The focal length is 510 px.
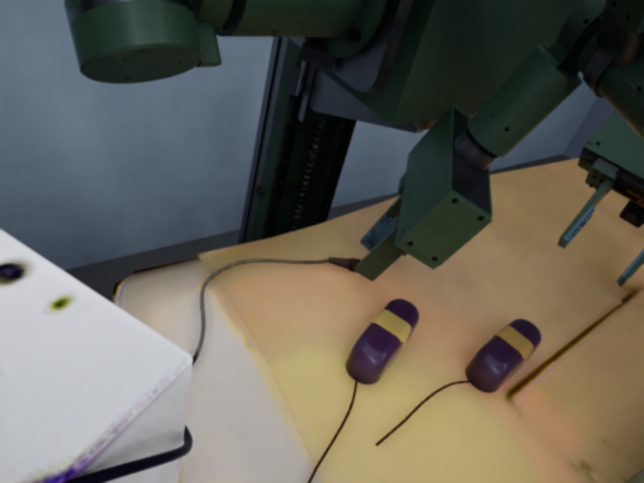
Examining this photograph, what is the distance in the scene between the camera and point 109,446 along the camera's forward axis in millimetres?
203

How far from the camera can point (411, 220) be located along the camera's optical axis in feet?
1.41

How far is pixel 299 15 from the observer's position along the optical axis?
1.363 ft

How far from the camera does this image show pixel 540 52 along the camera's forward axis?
377mm

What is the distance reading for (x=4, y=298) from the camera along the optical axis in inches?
9.40

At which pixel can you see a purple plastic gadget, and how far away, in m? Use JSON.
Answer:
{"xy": [489, 370], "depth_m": 0.464}

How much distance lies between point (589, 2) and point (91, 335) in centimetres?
36.9

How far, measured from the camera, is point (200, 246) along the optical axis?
1760 mm

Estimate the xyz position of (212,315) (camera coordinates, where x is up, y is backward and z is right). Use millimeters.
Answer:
(-67, -468, -99)

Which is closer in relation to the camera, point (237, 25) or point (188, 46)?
point (188, 46)

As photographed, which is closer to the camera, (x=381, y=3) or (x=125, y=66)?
(x=125, y=66)

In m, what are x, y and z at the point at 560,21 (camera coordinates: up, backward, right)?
(0.244, -0.571, 0.265)

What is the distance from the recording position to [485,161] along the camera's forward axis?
43.4cm

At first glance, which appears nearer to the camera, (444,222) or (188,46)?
(188,46)

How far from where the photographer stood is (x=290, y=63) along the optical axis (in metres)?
0.73

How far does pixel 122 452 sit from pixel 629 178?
20.60 inches

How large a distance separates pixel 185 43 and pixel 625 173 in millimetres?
444

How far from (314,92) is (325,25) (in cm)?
27.2
